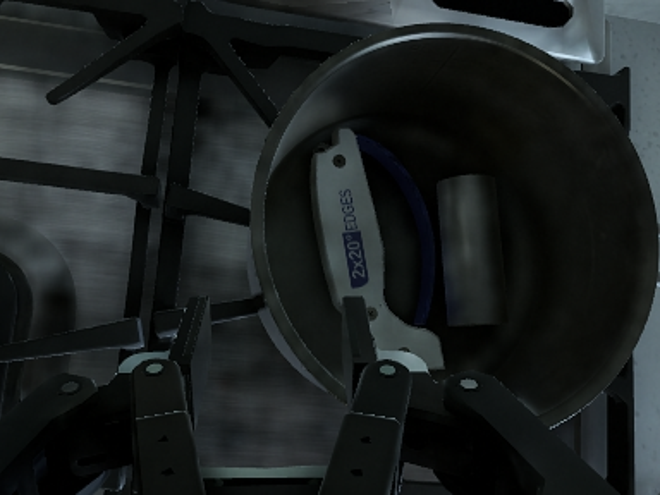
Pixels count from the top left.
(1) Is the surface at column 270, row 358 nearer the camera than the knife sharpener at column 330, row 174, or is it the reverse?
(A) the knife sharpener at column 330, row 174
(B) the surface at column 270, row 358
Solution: (A) the knife sharpener at column 330, row 174
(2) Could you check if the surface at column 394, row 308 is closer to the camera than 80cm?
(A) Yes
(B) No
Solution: (A) Yes
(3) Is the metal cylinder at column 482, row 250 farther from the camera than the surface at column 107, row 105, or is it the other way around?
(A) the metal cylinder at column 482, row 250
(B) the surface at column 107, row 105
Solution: (B) the surface at column 107, row 105
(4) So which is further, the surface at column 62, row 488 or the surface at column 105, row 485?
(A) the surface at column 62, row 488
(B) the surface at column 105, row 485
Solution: (B) the surface at column 105, row 485
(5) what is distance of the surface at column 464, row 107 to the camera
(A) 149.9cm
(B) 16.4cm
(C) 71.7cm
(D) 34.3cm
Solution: (D) 34.3cm
